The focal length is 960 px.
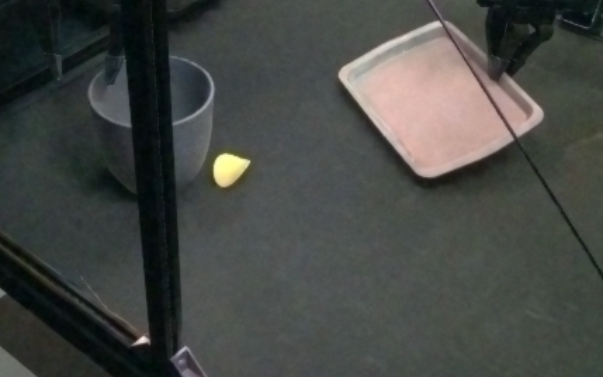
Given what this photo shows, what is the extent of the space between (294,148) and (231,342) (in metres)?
0.281

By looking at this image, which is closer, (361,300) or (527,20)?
(361,300)

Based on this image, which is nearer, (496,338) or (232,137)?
(496,338)

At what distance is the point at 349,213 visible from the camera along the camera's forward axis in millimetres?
975

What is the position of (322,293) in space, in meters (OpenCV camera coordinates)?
(0.019, 0.097, 0.891)

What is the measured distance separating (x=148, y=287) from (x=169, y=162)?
0.414 ft

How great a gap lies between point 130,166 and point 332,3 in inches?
18.65

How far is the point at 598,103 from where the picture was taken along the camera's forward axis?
113.5cm

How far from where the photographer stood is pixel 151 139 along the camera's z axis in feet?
2.036

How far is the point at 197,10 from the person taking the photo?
49.69 inches

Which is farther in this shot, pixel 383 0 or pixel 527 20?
pixel 383 0

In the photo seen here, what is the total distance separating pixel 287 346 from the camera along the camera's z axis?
2.759 ft

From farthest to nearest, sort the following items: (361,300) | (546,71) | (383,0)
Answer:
1. (383,0)
2. (546,71)
3. (361,300)

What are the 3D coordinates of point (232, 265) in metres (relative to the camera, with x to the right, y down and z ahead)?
(-0.066, 0.073, 0.913)

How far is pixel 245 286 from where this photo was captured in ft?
2.929

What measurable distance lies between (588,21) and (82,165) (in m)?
0.658

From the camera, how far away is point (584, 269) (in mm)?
930

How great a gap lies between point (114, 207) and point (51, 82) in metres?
0.245

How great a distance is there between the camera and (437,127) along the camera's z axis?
3.439 ft

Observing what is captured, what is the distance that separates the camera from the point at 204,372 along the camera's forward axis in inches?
32.11

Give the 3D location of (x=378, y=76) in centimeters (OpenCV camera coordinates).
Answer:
(8.9, -13.0, 112.6)

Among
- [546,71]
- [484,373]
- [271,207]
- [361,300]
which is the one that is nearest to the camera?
[484,373]

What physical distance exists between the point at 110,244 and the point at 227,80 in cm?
29.9
